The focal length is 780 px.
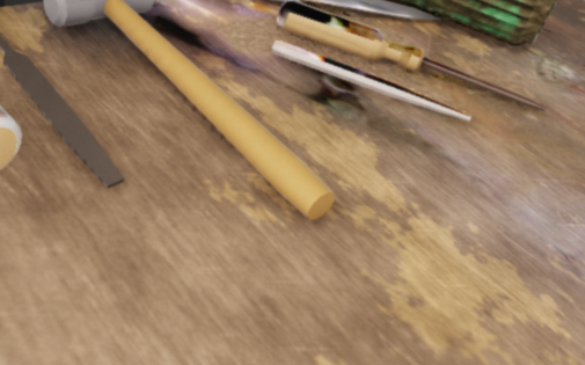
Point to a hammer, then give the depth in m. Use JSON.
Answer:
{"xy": [255, 146], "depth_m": 0.542}

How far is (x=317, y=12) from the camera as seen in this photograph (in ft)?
2.338

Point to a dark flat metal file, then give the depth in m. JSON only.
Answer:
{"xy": [26, 80], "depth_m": 0.565}

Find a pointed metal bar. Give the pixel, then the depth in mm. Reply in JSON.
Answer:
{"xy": [418, 100], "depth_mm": 678}

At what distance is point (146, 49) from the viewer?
0.609m

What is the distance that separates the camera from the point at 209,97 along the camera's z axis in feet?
1.869

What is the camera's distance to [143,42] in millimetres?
612

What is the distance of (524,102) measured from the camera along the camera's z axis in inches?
28.32

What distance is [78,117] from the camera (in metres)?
0.546

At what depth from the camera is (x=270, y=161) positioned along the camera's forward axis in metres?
0.533

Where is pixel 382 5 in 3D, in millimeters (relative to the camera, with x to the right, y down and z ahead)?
(87, -176, 809)

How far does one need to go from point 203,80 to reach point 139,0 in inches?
5.12

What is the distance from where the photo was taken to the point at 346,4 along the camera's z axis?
0.789 metres

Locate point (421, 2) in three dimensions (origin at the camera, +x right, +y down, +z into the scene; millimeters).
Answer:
(122, -175, 798)
